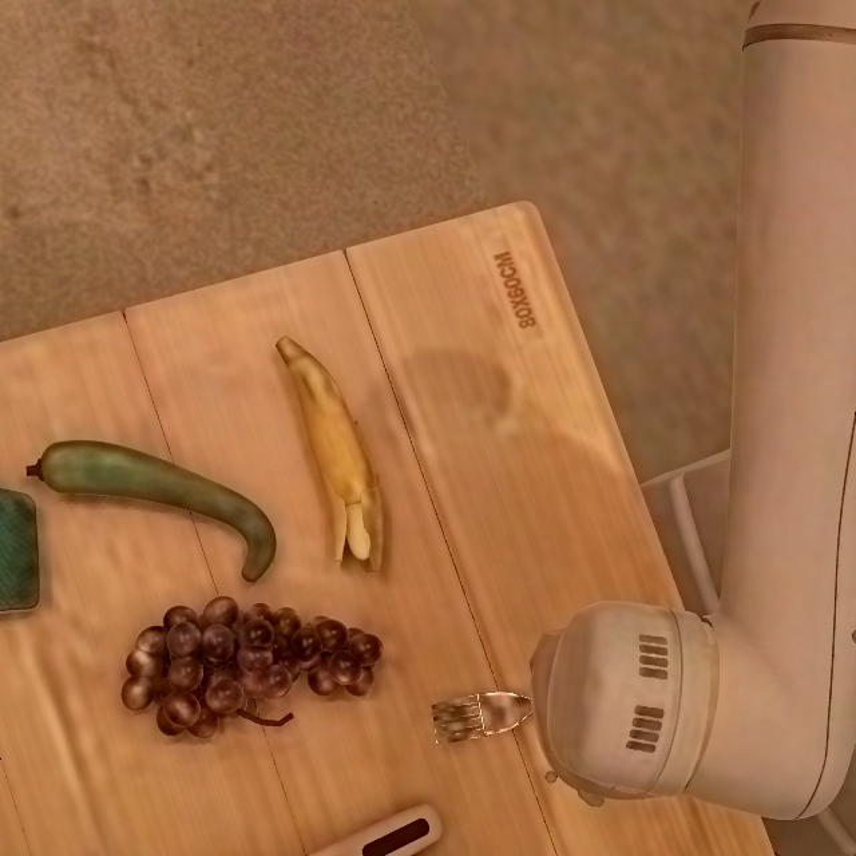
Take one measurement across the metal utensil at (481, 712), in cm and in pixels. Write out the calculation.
Real span ≈ 2.7 cm
Opposite edges: (478, 694), (486, 736)
Apparent span = √((486 - 478)² + (736 - 694)²) = 43 px
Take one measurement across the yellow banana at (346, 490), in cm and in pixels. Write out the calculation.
Real span ≈ 14.3 cm
Opposite edges: (309, 353), (369, 572)
Apparent span = √((369 - 309)² + (572 - 353)²) = 227 px
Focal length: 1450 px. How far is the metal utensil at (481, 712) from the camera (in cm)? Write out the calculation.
Distance = focal length × real span / apparent span = 1450 × 2.7 / 43 = 91.0 cm
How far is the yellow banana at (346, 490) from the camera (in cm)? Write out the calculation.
Distance = focal length × real span / apparent span = 1450 × 14.3 / 227 = 91.3 cm
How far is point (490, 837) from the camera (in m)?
0.908
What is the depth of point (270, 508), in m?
0.914
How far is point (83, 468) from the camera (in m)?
0.853
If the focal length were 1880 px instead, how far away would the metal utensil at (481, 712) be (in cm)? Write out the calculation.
Distance = focal length × real span / apparent span = 1880 × 2.7 / 43 = 118.0 cm
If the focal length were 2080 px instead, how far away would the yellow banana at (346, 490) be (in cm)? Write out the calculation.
Distance = focal length × real span / apparent span = 2080 × 14.3 / 227 = 131.0 cm
